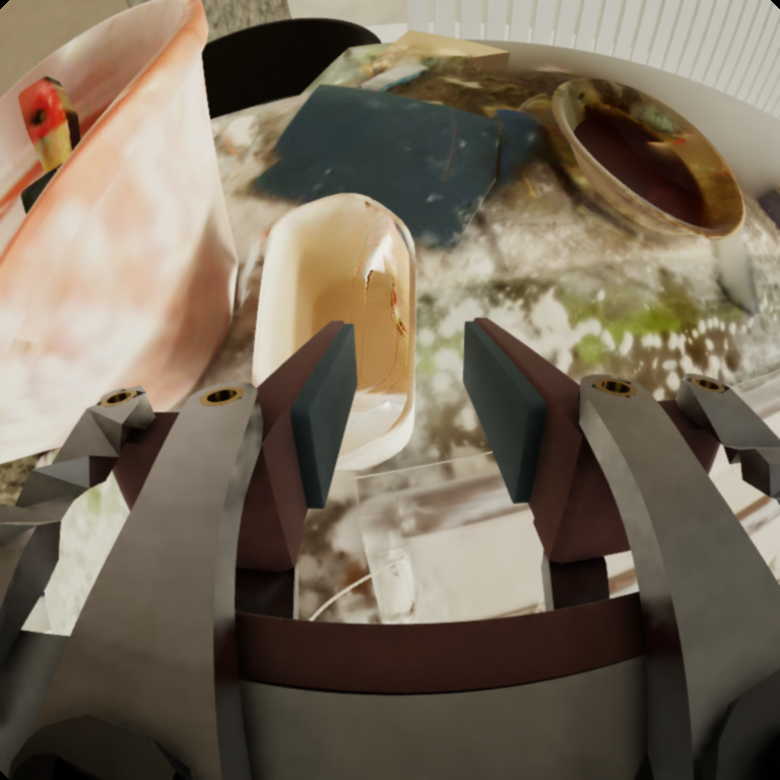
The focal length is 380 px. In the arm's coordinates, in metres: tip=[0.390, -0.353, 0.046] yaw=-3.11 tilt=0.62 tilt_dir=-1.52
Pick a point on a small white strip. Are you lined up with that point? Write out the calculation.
Small white strip: pixel (407, 74)
Where the gripper would land if it went straight down: (409, 358)
Offset right in the picture ≈ 0.009 m
Offset up in the picture ≈ 0.296 m
Picture right, in the arm's axes = (cos(yaw), sin(yaw)) = (cos(-3.11), sin(-3.11)) = (-1.000, -0.032)
Picture up, in the arm's axes = (-sin(yaw), cos(yaw)) = (0.032, -1.000)
Move = offset right × picture right + offset up × picture up = 0.009 × (-1.000, -0.032) + 0.296 × (0.032, -1.000) = (0.000, -0.296) m
Target = tip + move = (0.390, -0.353) + (0.000, -0.296) = (0.390, -0.649) m
Distance to move = √(0.000² + (-0.296)²) = 0.296 m
Lined up (within 0.02 m)? 0.296 ≥ 0.02, so no
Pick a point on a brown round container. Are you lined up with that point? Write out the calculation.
Brown round container: pixel (647, 166)
Where the gripper would land if it went straight down: (409, 358)
Offset right in the picture ≈ 0.204 m
Offset up in the picture ≈ 0.190 m
Picture right, in the arm's axes = (cos(yaw), sin(yaw)) = (cos(-3.11), sin(-3.11)) = (-1.000, -0.032)
Picture up, in the arm's axes = (-sin(yaw), cos(yaw)) = (0.032, -1.000)
Move = offset right × picture right + offset up × picture up = 0.204 × (-1.000, -0.032) + 0.190 × (0.032, -1.000) = (-0.198, -0.197) m
Target = tip + move = (0.390, -0.353) + (-0.198, -0.197) = (0.192, -0.550) m
Distance to move = √((-0.198)² + (-0.197)²) = 0.279 m
Lined up (within 0.02 m)? 0.279 ≥ 0.02, so no
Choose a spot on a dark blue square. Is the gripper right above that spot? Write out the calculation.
Dark blue square: pixel (440, 178)
Where the gripper would land if it went straight down: (409, 358)
Offset right in the picture ≈ 0.026 m
Offset up in the picture ≈ 0.153 m
Picture right, in the arm's axes = (cos(yaw), sin(yaw)) = (cos(-3.11), sin(-3.11)) = (-1.000, -0.032)
Picture up, in the arm's axes = (-sin(yaw), cos(yaw)) = (0.032, -1.000)
Move = offset right × picture right + offset up × picture up = 0.026 × (-1.000, -0.032) + 0.153 × (0.032, -1.000) = (-0.021, -0.154) m
Target = tip + move = (0.390, -0.353) + (-0.021, -0.154) = (0.369, -0.507) m
Distance to move = √((-0.021)² + (-0.154)²) = 0.155 m
Lined up (within 0.02 m)? 0.155 ≥ 0.02, so no
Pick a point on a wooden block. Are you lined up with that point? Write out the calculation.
Wooden block: pixel (485, 58)
Where the gripper would land if it went straight down: (409, 358)
Offset right in the picture ≈ 0.085 m
Offset up in the picture ≈ 0.326 m
Picture right, in the arm's axes = (cos(yaw), sin(yaw)) = (cos(-3.11), sin(-3.11)) = (-1.000, -0.032)
Picture up, in the arm's axes = (-sin(yaw), cos(yaw)) = (0.032, -1.000)
Move = offset right × picture right + offset up × picture up = 0.085 × (-1.000, -0.032) + 0.326 × (0.032, -1.000) = (-0.075, -0.329) m
Target = tip + move = (0.390, -0.353) + (-0.075, -0.329) = (0.315, -0.682) m
Distance to move = √((-0.075)² + (-0.329)²) = 0.337 m
Lined up (within 0.02 m)? 0.337 ≥ 0.02, so no
